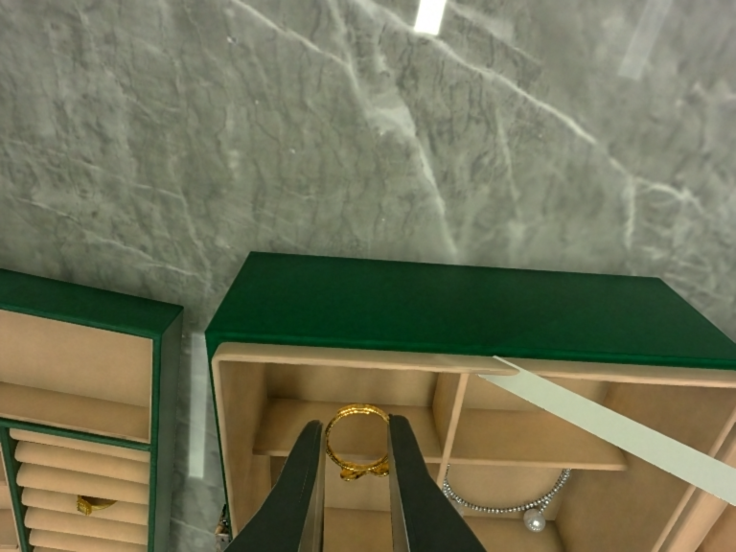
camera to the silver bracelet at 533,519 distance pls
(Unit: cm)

Around 24 cm.

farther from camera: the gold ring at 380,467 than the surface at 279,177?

no

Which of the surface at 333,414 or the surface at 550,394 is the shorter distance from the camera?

The nearer one is the surface at 550,394.

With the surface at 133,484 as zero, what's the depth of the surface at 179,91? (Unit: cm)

-7 cm, approximately.

